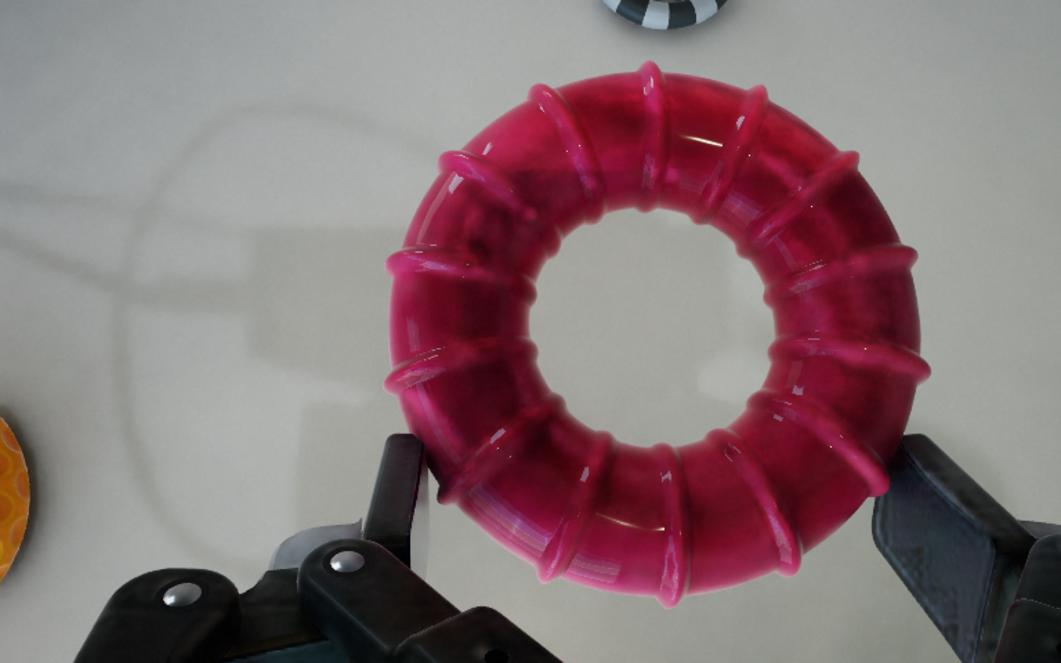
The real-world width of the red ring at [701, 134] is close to 8.9 centimeters.
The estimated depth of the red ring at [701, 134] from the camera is 15.8 centimeters.
